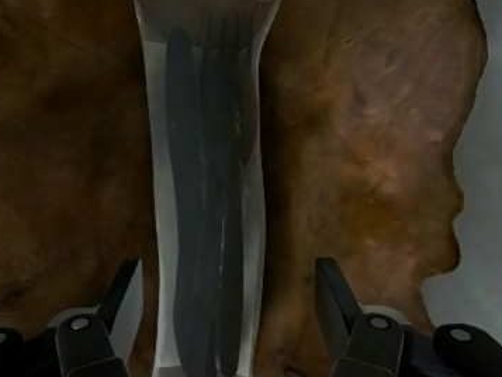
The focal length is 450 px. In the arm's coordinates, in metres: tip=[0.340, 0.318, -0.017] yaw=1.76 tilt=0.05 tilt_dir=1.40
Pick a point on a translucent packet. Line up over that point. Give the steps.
Translucent packet: pixel (197, 307)
Going straight down, the gripper lands at: (226, 245)
Offset right in the picture: about -0.012 m
Offset up in the picture: about -0.027 m
Picture right, in the arm's axes = (cos(yaw), sin(yaw)) = (cos(1.76), sin(1.76)) = (-0.188, 0.982)
Picture up, in the arm's axes = (-sin(yaw), cos(yaw)) = (-0.982, -0.188)
Move = offset right * picture right + offset up * picture up = -0.012 * (-0.188, 0.982) + (-0.027) * (-0.982, -0.188) = (0.029, -0.007) m
Target = tip + move = (0.340, 0.318) + (0.029, -0.007) = (0.369, 0.311) m
Distance to move = sqrt(0.029^2 + (-0.007)^2) = 0.030 m
Lined up already (within 0.02 m)? 0.030 >= 0.02, so no
